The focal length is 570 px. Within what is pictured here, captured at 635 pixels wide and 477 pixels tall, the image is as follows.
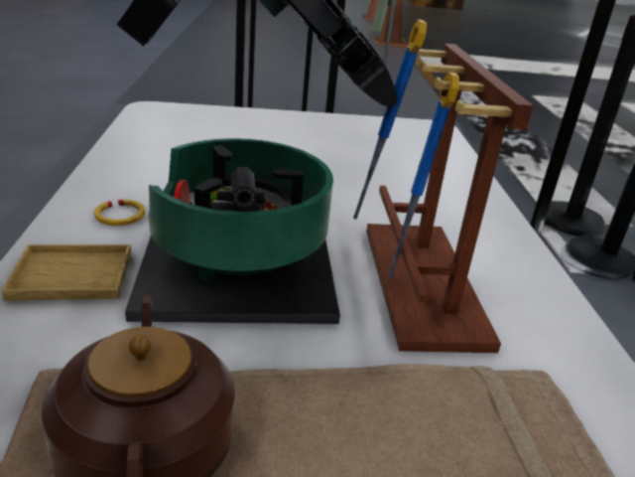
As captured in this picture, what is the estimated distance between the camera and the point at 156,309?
1.643 feet

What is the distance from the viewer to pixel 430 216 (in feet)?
2.007

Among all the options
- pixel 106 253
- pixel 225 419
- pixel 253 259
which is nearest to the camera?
pixel 225 419

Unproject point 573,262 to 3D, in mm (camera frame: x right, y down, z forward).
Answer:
(1008, 96, 2234)

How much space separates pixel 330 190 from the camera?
52.8 cm

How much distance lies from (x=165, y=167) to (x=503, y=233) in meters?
0.461

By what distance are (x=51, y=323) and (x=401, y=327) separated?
30.6 cm

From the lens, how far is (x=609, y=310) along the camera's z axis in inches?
78.83

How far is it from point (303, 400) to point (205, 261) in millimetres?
148

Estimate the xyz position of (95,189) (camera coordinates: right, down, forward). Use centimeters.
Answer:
(-28.0, -6.2, 71.7)

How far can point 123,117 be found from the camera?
0.949 m

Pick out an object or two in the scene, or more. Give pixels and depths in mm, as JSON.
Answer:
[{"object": "post", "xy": [599, 267], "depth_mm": 2201}, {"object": "tray", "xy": [52, 270], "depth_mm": 550}, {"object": "kettle", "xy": [96, 426], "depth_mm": 316}, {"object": "ring", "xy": [109, 223], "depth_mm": 639}, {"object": "charcoal", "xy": [241, 188], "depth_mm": 528}, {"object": "utensil", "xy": [404, 76], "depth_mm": 504}]

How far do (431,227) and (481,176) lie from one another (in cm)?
16.3

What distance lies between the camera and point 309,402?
424 mm

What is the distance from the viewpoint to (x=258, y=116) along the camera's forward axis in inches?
39.77

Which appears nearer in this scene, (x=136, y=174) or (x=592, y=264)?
(x=136, y=174)

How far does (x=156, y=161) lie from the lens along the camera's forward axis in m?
0.806

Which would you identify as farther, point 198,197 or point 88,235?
point 88,235
